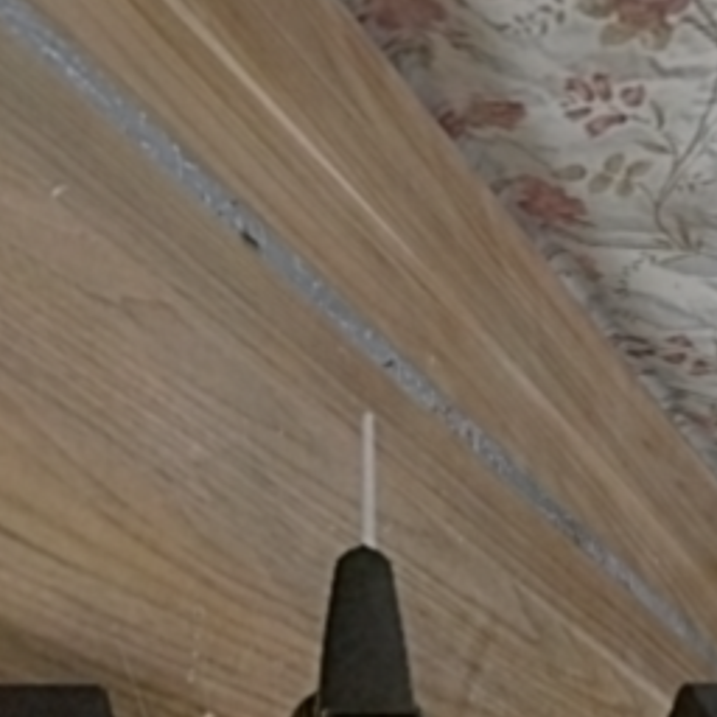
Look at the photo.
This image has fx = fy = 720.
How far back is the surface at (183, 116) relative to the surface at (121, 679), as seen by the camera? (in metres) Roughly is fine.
around 0.12m
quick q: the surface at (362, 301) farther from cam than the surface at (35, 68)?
yes
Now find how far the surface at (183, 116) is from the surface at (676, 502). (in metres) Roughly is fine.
around 0.62m
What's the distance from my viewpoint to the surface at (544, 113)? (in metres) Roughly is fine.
around 0.55m
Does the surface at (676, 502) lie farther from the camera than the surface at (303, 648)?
yes
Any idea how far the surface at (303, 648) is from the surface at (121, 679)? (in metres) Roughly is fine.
around 0.09m
